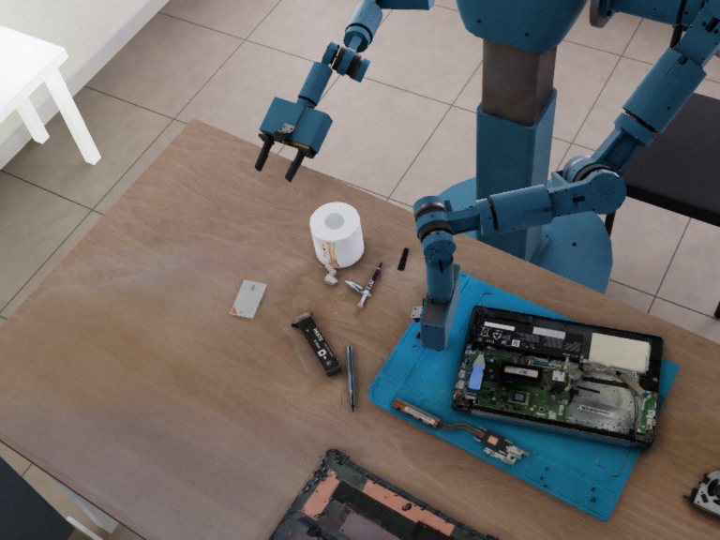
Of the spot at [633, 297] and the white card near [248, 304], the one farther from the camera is the spot at [633, 297].
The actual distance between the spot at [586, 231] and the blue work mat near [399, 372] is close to 3.1 ft.
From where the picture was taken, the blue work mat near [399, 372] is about 5.7 ft away.
